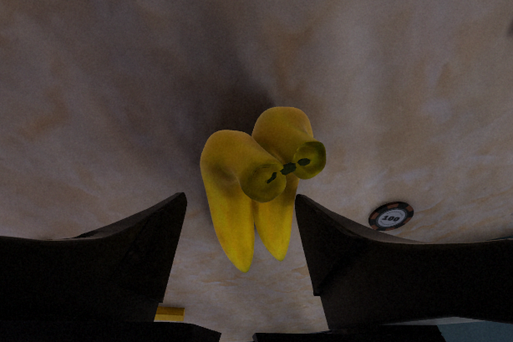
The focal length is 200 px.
left or right from the jaws to the poker chip	right
distance from fingertips to the point at column 505, row 75	18.6 cm
the point at column 282, row 39 left-right offset from the jaws	2.5 cm right
the poker chip forward offset from the gripper tips along the tool axis	1.3 cm
approach-axis distance from the gripper tips to the point at column 282, row 39	5.0 cm
